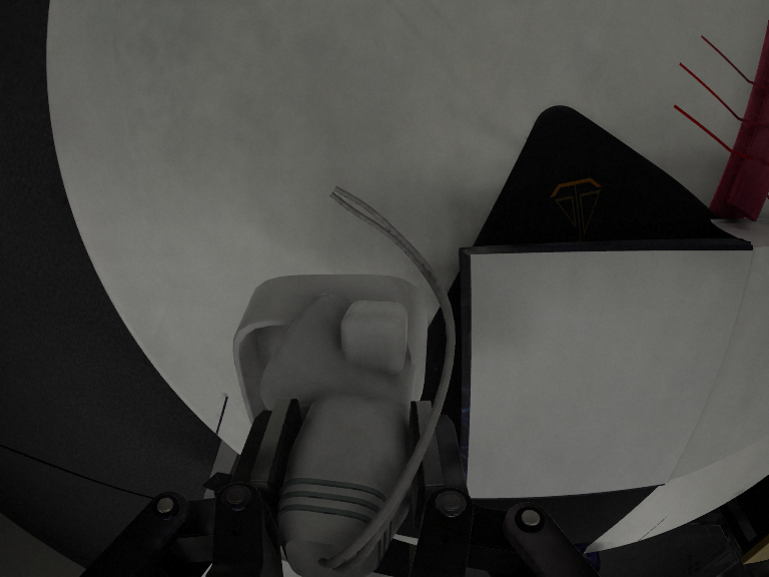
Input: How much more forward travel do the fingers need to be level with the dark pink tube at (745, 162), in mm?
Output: 122
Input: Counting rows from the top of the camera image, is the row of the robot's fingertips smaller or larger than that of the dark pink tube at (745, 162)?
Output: larger
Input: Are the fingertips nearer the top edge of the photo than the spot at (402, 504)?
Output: yes
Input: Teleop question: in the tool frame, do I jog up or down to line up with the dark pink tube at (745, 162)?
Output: up
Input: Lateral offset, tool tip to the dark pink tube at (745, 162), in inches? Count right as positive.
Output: +11.0
